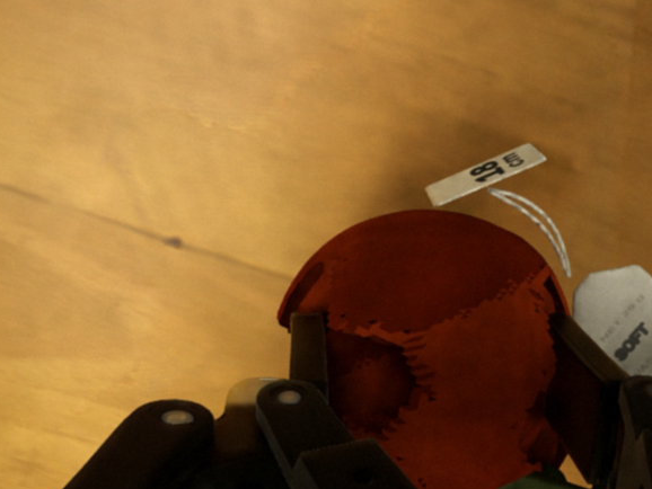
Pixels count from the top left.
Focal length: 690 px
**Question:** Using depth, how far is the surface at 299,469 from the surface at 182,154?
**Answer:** approx. 17.4 centimeters

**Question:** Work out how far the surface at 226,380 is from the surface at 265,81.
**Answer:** approx. 11.7 centimeters

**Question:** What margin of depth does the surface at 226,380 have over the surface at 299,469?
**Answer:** approx. 17.8 centimeters

